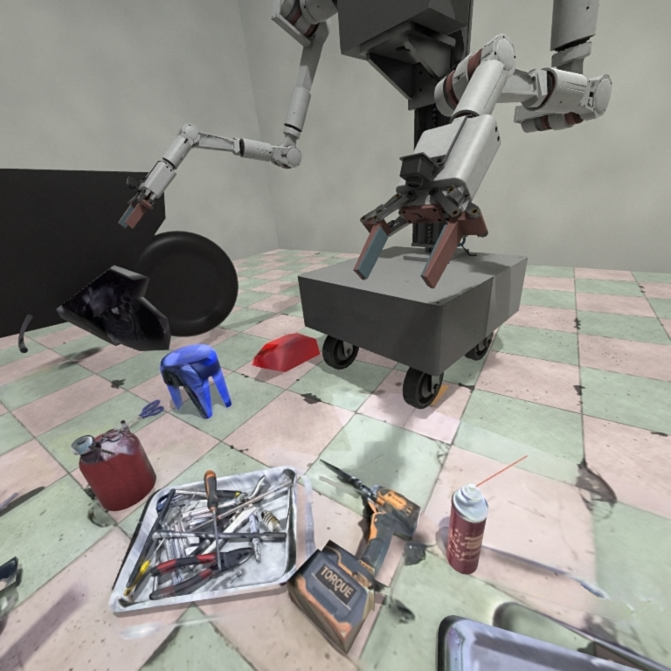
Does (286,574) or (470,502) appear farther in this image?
(286,574)

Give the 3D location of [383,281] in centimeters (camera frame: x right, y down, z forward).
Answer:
(14.5, -16.1, 92.7)

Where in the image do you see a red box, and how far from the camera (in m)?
(293, 345), 1.221 m

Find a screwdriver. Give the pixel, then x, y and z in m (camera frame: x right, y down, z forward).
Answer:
[208, 482], at (-0.298, 0.345, 0.727)

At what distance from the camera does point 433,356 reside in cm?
77.4

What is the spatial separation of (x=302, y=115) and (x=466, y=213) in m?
1.04

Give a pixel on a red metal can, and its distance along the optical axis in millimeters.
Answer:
(116,475), 711 millimeters

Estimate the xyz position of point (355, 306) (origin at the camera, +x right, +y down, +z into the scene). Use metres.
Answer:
(0.058, -0.087, 0.921)

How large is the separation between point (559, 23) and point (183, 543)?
3.926ft

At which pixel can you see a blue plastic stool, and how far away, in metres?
(191, 363), 0.953 metres

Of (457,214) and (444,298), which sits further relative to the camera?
(444,298)

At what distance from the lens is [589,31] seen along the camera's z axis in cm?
52.8

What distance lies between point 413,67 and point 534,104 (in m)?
0.61

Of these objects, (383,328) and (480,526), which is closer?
(480,526)

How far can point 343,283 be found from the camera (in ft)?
3.11

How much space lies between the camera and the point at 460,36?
0.81m

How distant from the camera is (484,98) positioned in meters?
0.34

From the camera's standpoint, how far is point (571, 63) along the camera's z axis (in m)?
0.56

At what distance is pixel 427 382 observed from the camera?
0.93m

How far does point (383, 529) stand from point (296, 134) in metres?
1.21

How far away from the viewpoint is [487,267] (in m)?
0.96
